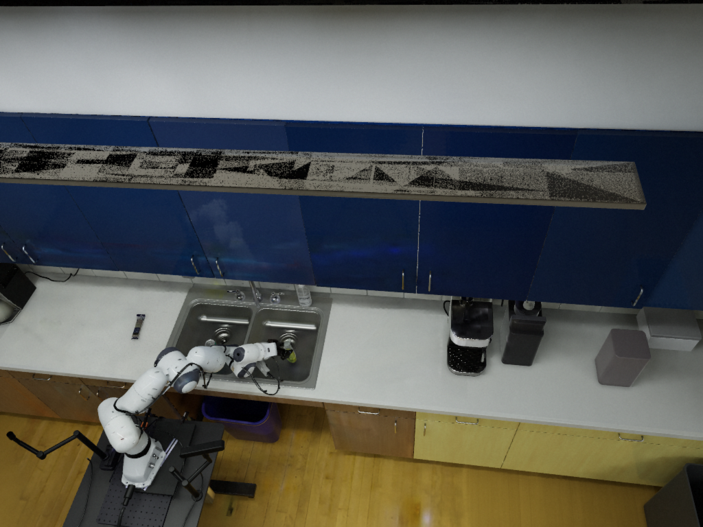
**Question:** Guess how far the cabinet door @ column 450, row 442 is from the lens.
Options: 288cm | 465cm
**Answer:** 288cm

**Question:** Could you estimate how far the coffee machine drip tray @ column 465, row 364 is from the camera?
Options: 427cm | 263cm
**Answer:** 263cm

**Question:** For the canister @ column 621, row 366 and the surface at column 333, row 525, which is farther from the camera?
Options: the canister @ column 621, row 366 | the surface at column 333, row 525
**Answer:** the surface at column 333, row 525

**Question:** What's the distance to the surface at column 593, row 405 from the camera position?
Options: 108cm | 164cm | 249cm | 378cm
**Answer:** 249cm

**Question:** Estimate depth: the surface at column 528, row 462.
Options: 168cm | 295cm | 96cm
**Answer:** 295cm

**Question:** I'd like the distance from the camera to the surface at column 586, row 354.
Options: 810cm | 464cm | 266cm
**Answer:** 266cm

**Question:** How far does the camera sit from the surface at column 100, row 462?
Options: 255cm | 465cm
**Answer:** 255cm

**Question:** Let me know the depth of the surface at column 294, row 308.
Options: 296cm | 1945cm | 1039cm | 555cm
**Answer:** 296cm

